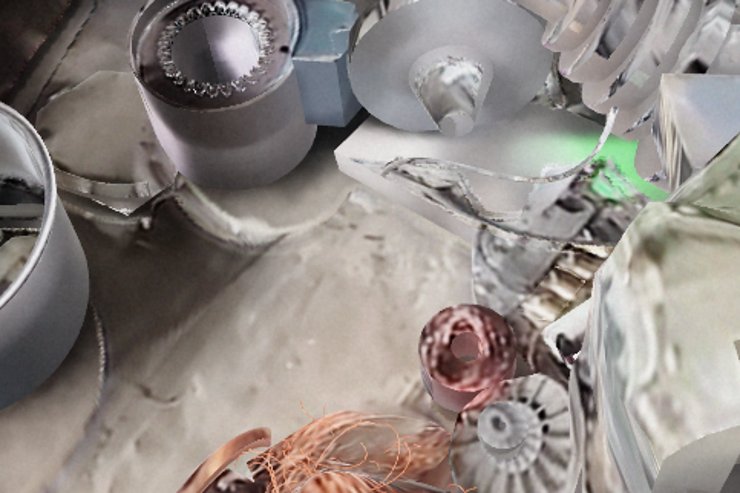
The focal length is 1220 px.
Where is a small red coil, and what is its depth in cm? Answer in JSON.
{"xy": [468, 328], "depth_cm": 67.5}
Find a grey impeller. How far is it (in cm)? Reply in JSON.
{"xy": [501, 460], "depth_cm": 62.9}
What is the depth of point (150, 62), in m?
0.760
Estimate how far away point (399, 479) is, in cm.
62.0
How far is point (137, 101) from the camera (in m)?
0.820
